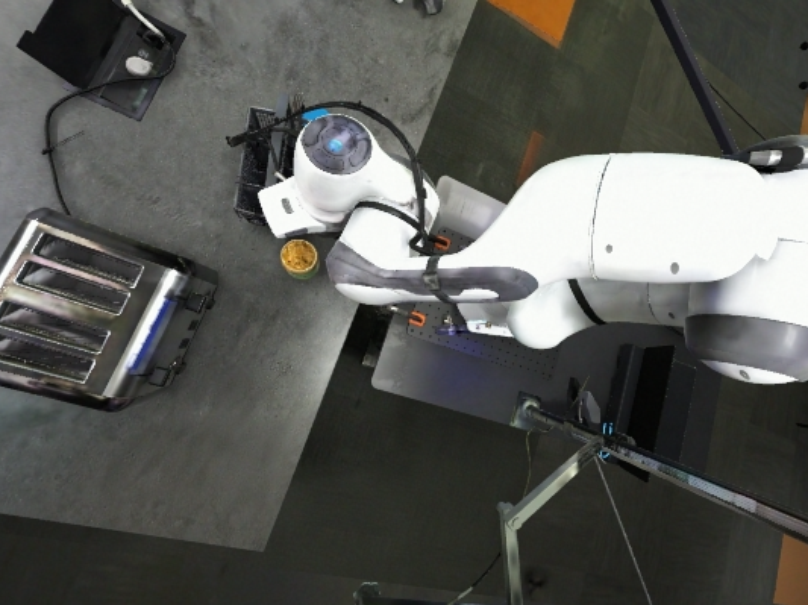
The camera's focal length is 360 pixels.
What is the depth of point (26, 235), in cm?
55.4
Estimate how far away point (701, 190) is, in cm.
25.0
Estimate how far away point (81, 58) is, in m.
0.727
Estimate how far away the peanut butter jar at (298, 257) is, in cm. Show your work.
Physical size ≈ 8.7 cm
Edges: (285, 244), (315, 274)
Apparent size = √((315 − 285)² + (274 − 244)²) = 42 px
Depth = focal length × physical size / apparent size = 360 × 8.7 / 42 = 74.6 cm
